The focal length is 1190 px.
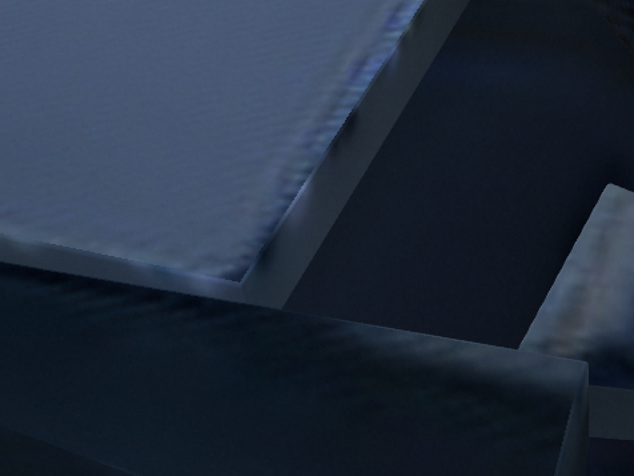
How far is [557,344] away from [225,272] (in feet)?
0.181

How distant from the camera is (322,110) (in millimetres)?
220

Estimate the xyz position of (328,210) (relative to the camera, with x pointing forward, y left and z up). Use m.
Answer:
(0.215, -0.002, 0.005)

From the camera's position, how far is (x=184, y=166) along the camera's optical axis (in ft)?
0.704

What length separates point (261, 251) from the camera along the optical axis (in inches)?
7.66

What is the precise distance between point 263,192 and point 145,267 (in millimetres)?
24

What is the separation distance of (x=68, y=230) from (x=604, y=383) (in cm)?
9.3

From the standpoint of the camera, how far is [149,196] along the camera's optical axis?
21.0cm

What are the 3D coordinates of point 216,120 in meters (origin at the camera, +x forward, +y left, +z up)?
(0.223, 0.019, 0.022)

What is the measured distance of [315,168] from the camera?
20.8 cm

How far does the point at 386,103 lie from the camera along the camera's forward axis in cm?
23.2

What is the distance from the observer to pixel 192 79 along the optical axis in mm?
235

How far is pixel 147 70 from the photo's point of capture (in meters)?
0.240

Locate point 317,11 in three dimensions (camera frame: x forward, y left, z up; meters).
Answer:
(0.245, 0.000, 0.046)

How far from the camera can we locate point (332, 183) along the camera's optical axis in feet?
0.704
